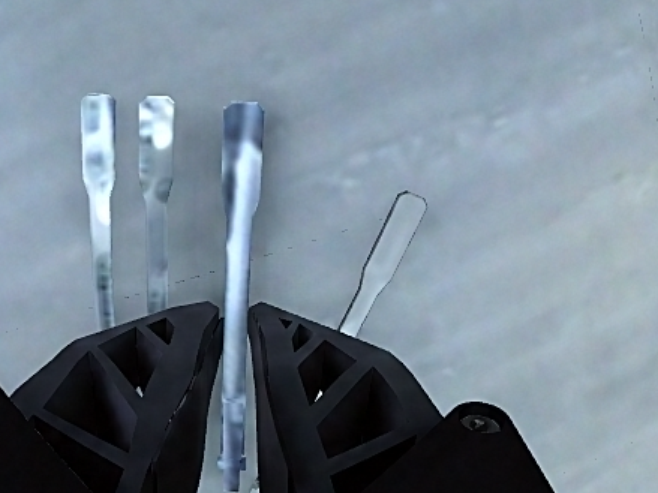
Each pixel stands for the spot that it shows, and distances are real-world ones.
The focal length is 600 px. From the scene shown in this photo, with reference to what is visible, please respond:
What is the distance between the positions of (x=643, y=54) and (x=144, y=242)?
132 millimetres

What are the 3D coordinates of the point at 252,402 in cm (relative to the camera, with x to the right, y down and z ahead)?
(-2.0, 4.1, 15.4)

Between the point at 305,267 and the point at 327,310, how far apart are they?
13 millimetres

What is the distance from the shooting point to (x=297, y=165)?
0.13m

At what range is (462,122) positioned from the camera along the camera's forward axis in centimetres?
13.4

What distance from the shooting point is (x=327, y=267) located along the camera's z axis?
0.14 metres

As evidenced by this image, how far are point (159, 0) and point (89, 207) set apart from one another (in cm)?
4.9

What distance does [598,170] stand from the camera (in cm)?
14.3

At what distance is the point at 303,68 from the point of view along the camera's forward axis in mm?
126

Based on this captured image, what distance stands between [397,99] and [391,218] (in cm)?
2.7

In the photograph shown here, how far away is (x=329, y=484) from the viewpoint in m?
0.06

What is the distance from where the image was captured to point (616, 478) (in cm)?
18.4

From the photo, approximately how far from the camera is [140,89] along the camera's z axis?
123 mm

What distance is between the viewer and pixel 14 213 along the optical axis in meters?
0.13

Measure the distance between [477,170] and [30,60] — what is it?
10.6 centimetres

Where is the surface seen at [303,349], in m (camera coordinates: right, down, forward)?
(-0.004, 0.017, 0.097)

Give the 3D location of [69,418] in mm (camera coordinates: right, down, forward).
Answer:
(-37, 26, 79)
